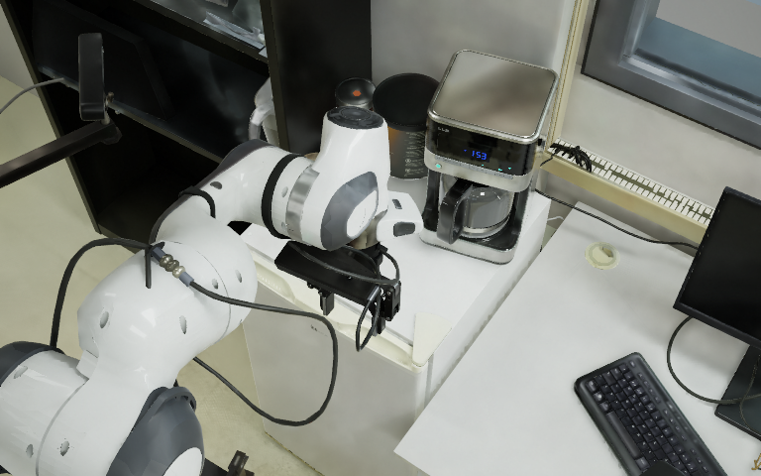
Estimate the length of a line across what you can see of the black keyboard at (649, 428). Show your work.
Actual size ~ 16.2 cm
Opposite edges: (614, 454), (679, 407)
Size in pixels = sqrt((679 - 614)**2 + (454 - 407)**2) = 80 px
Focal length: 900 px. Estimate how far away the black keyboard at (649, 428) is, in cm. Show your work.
Distance from the camera = focal length * actual size / size in pixels = 900 * 16.2 / 80 = 182.2 cm
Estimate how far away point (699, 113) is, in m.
1.76
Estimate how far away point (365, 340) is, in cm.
115.0
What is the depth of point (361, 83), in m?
1.95
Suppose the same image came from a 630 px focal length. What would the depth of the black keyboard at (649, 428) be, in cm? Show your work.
Distance from the camera = focal length * actual size / size in pixels = 630 * 16.2 / 80 = 127.6 cm
